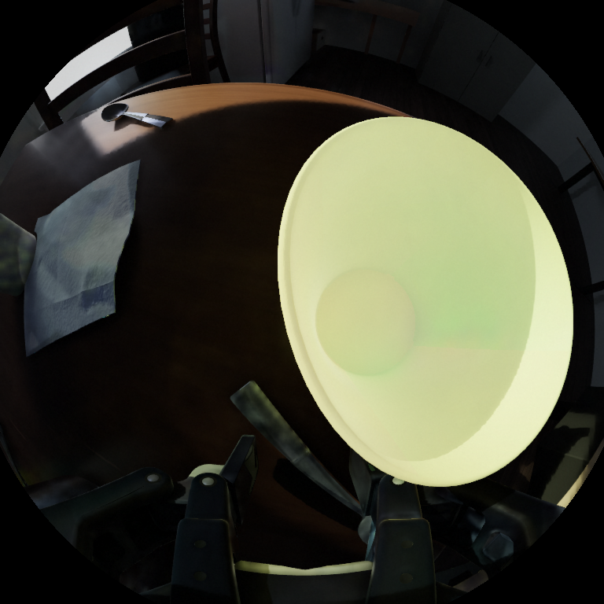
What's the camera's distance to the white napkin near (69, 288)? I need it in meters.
0.105 m.
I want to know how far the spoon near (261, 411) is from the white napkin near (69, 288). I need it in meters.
0.160 m.
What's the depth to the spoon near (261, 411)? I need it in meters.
0.100 m.
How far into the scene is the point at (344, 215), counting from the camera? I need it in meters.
0.065 m.
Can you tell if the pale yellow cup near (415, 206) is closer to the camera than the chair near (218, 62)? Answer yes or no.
Yes.
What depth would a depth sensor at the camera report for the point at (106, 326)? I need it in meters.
0.108 m.
